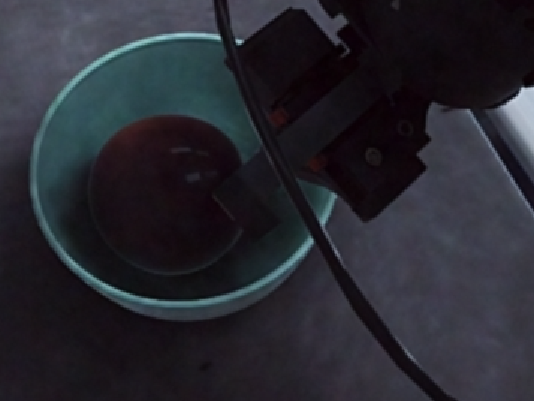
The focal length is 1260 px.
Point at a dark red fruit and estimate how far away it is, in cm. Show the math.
Position in the image: (171, 169)
Edge pixels: (162, 273), (169, 113)
Apparent span = sqrt((169 - 162)^2 + (273 - 113)^2) = 160 px
Actual span: about 6.2 cm
Distance = focal length * actual span / apparent span = 1260 * 6.2 / 160 = 48.8 cm
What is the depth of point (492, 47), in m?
0.313
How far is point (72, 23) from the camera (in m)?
0.598
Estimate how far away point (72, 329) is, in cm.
51.6
